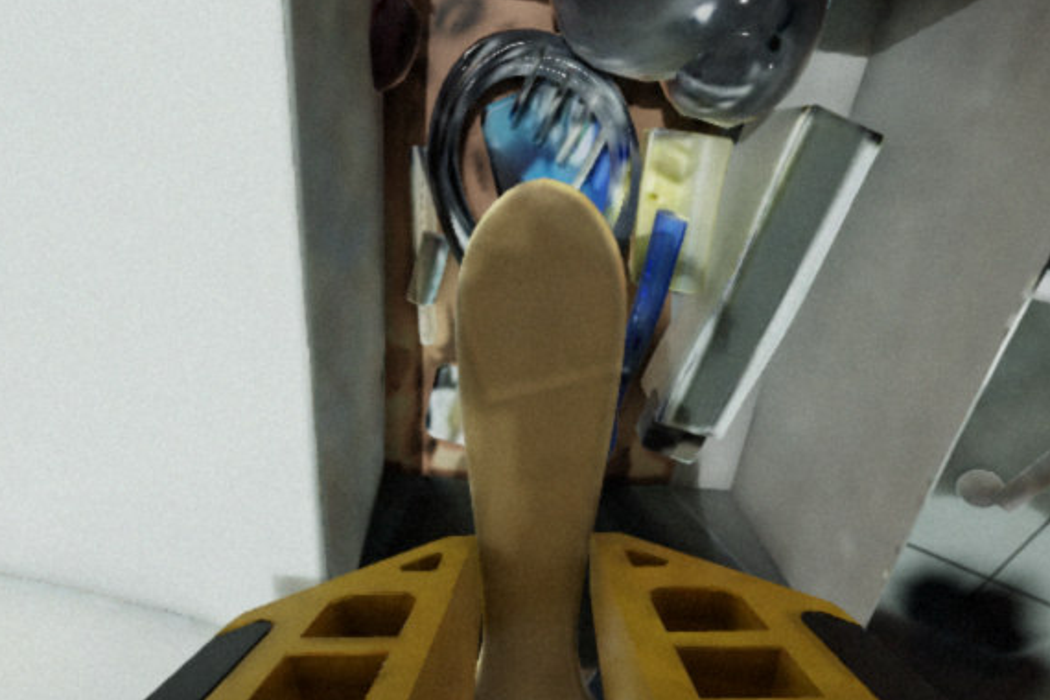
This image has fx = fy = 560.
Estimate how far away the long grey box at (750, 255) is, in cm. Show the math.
True span ≈ 14.1 cm
Edge pixels: (652, 451), (825, 108)
Apparent span = √((825 - 652)² + (451 - 108)²) = 384 px
Distance = focal length · true span / apparent span = 560 · 14.1 / 384 = 20.6 cm
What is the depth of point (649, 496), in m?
0.289
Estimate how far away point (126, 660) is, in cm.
18.0
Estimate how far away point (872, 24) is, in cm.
21.2
